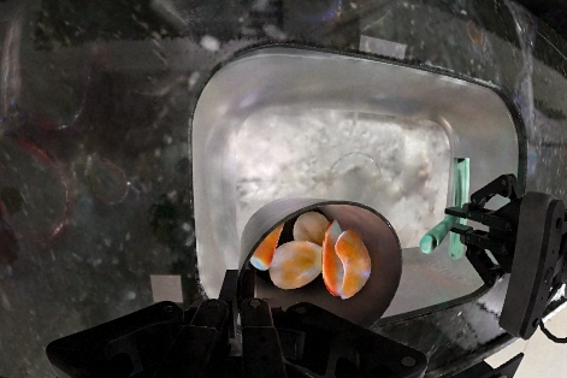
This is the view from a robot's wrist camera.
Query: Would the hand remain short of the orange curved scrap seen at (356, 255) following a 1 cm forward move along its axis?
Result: yes
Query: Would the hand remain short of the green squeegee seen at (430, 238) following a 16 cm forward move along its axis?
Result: no
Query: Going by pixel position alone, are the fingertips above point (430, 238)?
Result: No.
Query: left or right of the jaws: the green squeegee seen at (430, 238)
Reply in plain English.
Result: The side of the gripper that the green squeegee seen at (430, 238) is on is the right.
